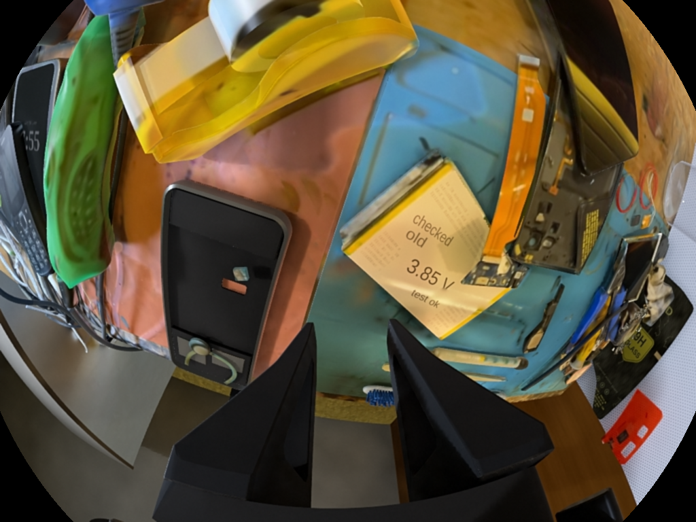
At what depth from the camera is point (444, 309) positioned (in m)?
0.142

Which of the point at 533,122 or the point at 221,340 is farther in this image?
the point at 221,340

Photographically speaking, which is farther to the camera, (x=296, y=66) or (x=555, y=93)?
(x=555, y=93)

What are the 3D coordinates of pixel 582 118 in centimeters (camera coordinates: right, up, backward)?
(12.1, 7.3, -8.1)

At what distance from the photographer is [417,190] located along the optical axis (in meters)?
0.108

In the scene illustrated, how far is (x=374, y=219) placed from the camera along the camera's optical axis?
0.116 m

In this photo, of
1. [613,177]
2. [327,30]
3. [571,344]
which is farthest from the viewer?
[571,344]

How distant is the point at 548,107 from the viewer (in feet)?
0.286

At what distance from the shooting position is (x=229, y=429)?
0.137ft

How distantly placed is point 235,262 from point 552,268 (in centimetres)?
18.7

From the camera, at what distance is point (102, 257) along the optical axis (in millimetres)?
99

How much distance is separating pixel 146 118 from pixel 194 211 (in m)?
0.058

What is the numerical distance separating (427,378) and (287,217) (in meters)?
0.090

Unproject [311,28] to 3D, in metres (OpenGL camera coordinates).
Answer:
(-0.011, 0.069, -0.055)

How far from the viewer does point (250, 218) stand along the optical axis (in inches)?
4.45

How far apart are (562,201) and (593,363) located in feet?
0.830

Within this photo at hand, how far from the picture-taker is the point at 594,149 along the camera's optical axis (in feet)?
0.290
